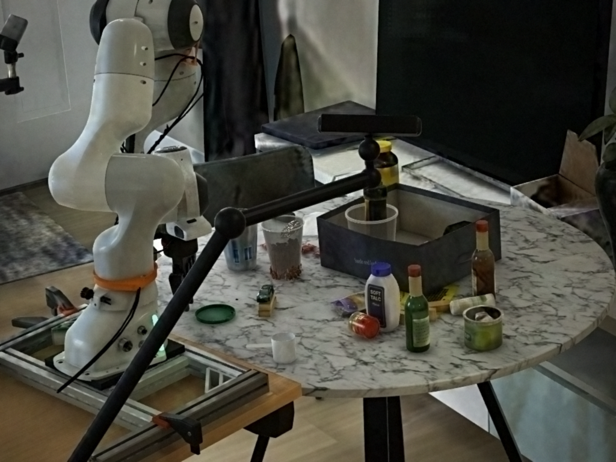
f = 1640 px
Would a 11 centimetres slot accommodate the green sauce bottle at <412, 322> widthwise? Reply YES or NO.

YES

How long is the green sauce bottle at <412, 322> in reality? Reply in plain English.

About 16 centimetres, I think.

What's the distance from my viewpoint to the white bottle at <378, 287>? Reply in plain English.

I'd say 333 centimetres.

